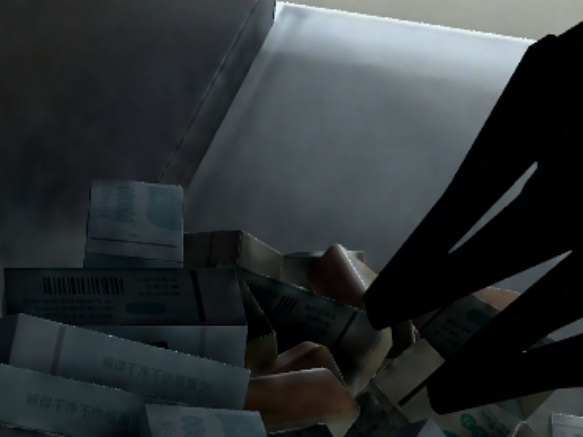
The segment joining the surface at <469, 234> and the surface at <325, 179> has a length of 7 cm.
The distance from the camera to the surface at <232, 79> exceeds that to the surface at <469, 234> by 14 cm.
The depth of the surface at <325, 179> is 91 cm.
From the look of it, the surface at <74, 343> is 49 cm from the camera.
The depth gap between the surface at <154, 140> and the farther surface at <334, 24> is 32 cm.
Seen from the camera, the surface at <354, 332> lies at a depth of 64 cm.
